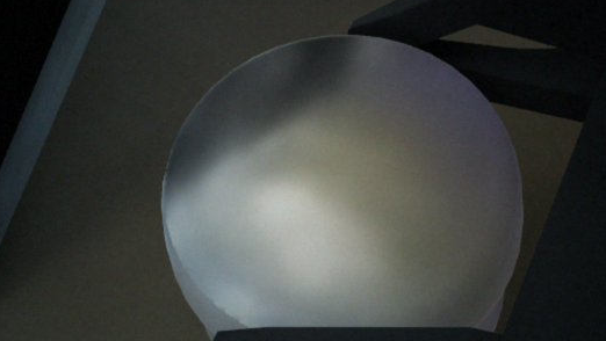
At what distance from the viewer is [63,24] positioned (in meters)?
0.34

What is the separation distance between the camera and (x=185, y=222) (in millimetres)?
289

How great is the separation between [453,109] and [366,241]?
0.03 m

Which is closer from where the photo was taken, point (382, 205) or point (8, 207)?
point (382, 205)

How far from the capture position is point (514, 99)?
312 millimetres

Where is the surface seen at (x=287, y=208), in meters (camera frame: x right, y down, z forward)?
(-0.003, 0.007, 0.289)

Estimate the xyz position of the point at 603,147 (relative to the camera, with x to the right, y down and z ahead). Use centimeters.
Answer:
(4.6, -0.3, 23.6)

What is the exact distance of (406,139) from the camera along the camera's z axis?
294 mm

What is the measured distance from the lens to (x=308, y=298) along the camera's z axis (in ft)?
0.92

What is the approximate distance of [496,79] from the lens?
30.8cm

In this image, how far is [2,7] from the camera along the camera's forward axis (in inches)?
13.74

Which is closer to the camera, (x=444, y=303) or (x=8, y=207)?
(x=444, y=303)

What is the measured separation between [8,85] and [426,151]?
0.11 meters

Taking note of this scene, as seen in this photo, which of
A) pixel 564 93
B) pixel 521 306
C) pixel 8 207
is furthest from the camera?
pixel 8 207

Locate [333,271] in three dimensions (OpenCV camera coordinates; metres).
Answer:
(0.006, 0.019, 0.282)

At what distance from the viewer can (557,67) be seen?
0.31 meters

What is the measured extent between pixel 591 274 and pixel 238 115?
0.10 metres

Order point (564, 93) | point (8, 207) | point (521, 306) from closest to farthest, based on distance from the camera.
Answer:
point (521, 306)
point (564, 93)
point (8, 207)

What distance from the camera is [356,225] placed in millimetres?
286

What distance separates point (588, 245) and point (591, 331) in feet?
0.05

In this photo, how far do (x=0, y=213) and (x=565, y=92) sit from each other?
14.0cm
